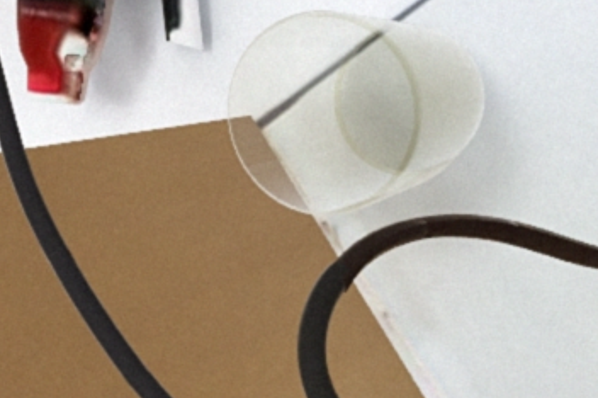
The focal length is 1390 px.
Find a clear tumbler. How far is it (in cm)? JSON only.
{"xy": [328, 113], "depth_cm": 58.3}
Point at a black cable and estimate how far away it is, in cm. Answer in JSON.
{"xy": [357, 254], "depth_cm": 33.5}
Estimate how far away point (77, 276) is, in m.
0.364
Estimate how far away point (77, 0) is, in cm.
58.5
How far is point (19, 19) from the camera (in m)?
0.598
